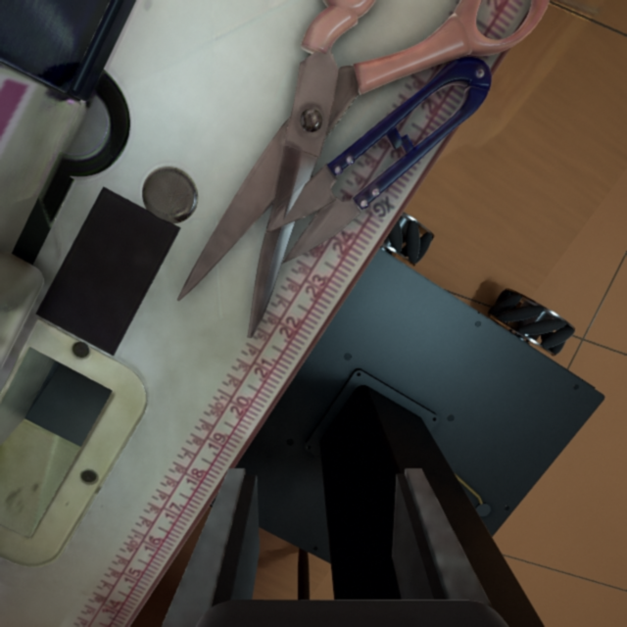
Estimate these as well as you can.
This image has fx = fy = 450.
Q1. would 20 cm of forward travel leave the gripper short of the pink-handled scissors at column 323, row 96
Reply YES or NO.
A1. NO

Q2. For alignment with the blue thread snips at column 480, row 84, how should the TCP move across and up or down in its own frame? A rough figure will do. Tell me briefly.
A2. The gripper should go 7 cm right and 12 cm up.

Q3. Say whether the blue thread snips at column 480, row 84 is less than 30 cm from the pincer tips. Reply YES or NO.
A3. YES

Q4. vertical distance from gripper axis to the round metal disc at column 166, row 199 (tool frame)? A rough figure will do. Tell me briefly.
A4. 8 cm up in the tool frame.

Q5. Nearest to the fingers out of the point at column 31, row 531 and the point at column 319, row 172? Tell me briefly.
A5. Pretty sure it's the point at column 319, row 172.

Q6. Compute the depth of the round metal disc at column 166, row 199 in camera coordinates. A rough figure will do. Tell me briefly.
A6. It's roughly 21 cm from the lens.

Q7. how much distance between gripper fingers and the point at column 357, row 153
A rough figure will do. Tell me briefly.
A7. My estimate: 15 cm.

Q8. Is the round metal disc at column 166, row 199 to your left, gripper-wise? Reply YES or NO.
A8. YES

